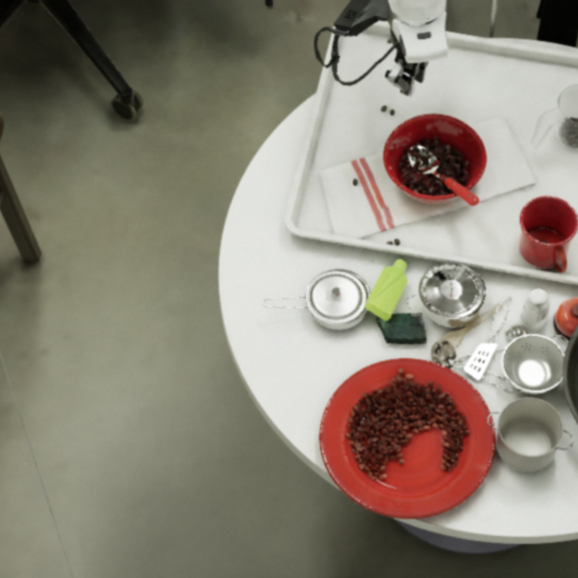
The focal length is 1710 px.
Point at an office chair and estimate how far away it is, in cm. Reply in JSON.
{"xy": [6, 9], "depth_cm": 370.5}
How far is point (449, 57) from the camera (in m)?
2.900
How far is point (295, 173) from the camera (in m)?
2.751
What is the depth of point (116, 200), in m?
3.629
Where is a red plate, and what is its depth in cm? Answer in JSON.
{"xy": [431, 486], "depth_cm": 250.7}
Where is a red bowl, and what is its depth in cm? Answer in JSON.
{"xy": [475, 149], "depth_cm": 275.1}
